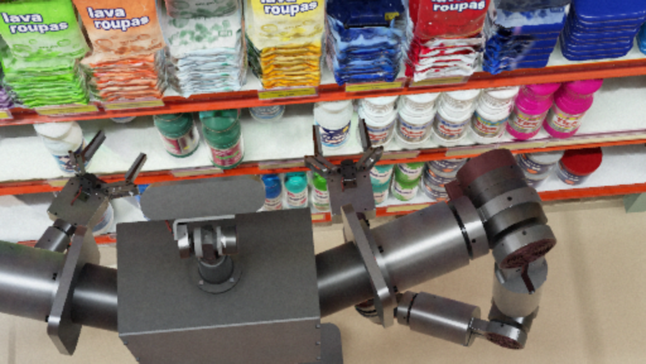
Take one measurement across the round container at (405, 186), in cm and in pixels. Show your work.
True span ≈ 6.6 cm
Edge pixels: (391, 185), (417, 188)
Span in the image = √((417 - 391)² + (188 - 185)²) = 26 px
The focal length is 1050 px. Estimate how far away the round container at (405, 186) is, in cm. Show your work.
Depth = focal length × true span / span in the image = 1050 × 6.6 / 26 = 266.5 cm
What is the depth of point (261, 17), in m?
1.688
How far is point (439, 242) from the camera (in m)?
1.508
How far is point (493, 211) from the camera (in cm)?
152.1
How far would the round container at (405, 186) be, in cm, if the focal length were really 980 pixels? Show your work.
Depth = focal length × true span / span in the image = 980 × 6.6 / 26 = 248.8 cm
